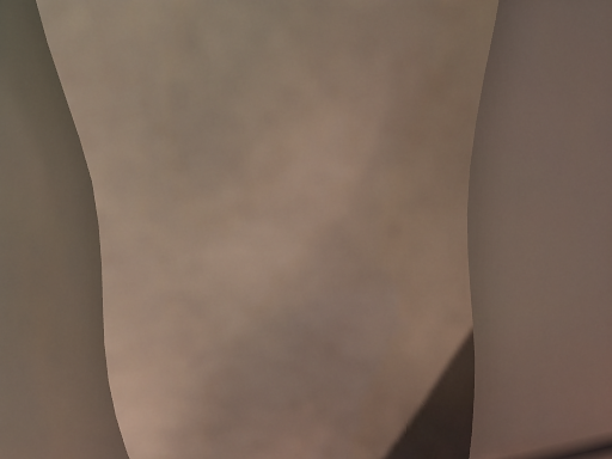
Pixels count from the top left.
> Camera-to-spot at [424, 142] range?
A: 16.7 cm B: 8.7 cm
B
> Camera-to-spot at [118, 153] range?
A: 8.7 cm B: 15.3 cm
A
> Camera-to-spot at [297, 134] range?
A: 8.7 cm B: 6.0 cm
A
> Camera-to-spot at [344, 84] range?
A: 16.1 cm B: 4.4 cm C: 8.4 cm D: 30.7 cm
C
